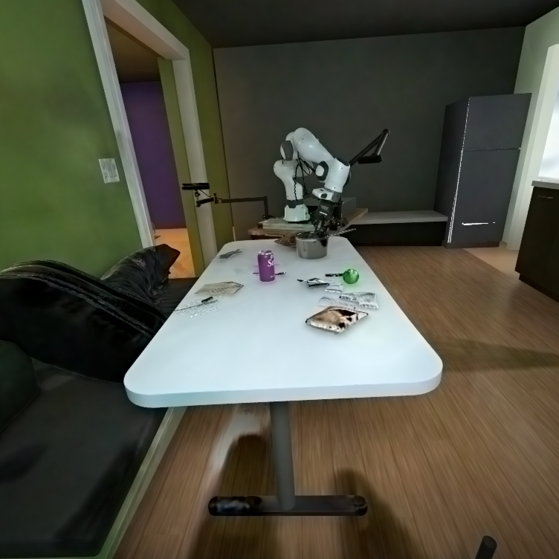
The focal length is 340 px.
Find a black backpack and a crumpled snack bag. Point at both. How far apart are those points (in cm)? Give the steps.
Black backpack: at (75, 312), depth ~ 101.5 cm
Crumpled snack bag: at (340, 321), depth ~ 96.7 cm
Offset across the image ~ 79.3 cm
Depth offset = 101.5 - 96.7 = 4.8 cm
Straight-line distance = sqrt(offset across the image**2 + depth offset**2) = sqrt(79.3**2 + 4.8**2) = 79.4 cm
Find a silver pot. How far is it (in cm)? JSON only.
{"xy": [314, 250], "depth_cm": 163.3}
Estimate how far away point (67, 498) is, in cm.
75.4
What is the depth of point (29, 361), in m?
1.036
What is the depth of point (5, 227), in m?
1.193
